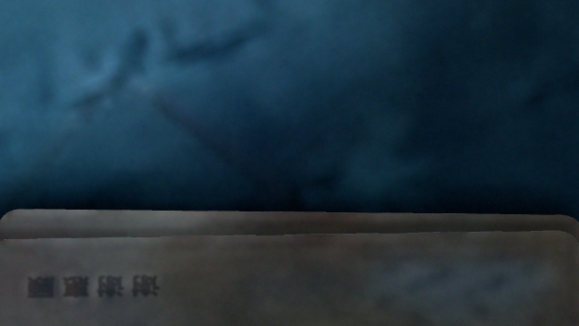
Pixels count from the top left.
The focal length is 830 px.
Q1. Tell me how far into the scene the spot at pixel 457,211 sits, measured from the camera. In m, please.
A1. 0.125m.

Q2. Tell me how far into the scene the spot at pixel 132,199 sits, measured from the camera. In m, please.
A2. 0.126m.

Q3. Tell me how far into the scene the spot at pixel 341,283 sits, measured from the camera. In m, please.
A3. 0.120m.

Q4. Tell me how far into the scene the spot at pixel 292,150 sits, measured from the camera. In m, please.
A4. 0.125m.

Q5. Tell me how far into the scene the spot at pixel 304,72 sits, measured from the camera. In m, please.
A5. 0.125m.

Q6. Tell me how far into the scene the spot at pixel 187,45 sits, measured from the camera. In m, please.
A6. 0.125m.

